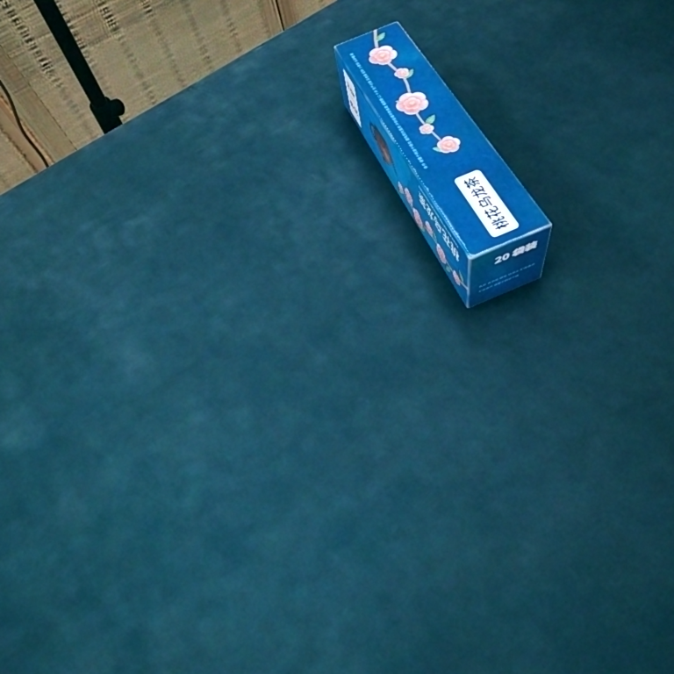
Query: In this picture, how far from the camera is the long blue box at pixel (399, 119)?
Options: 225 mm | 397 mm | 72 mm | 127 mm
Result: 397 mm
Query: depth of the surface at (218, 586)
Options: 821 mm | 328 mm | 519 mm
Result: 328 mm
Query: How much farther away does the surface at (86, 35) sit than the surface at (193, 147)?
Options: 524 mm | 287 mm
Result: 524 mm
Query: Which lies at the greater depth: the surface at (571, 474) or the surface at (457, 120)?
Options: the surface at (571, 474) | the surface at (457, 120)
Result: the surface at (457, 120)
Query: How far is the surface at (541, 577) from where the picture was taken?
Options: 176 mm | 304 mm
Result: 304 mm
Query: how far away is the surface at (346, 544) from the camera in this shot
Options: 327 mm | 1668 mm | 969 mm | 563 mm
Result: 327 mm
